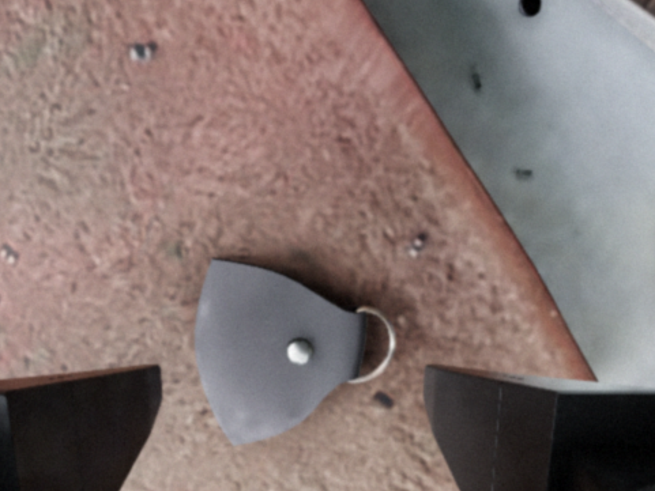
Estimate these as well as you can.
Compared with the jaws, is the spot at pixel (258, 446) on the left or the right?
Relative to the end effector, the spot at pixel (258, 446) falls on the left.
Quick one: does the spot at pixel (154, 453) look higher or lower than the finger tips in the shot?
In the shot, the spot at pixel (154, 453) appears lower than the finger tips.
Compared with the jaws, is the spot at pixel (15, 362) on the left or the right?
Relative to the end effector, the spot at pixel (15, 362) falls on the left.
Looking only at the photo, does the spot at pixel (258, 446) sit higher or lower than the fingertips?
The spot at pixel (258, 446) is lower in the photo.
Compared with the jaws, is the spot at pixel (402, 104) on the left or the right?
Relative to the end effector, the spot at pixel (402, 104) falls on the right.
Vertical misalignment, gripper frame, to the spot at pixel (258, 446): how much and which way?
From the hand camera's perspective, the spot at pixel (258, 446) is offset from the gripper centerline by 36 millimeters down.
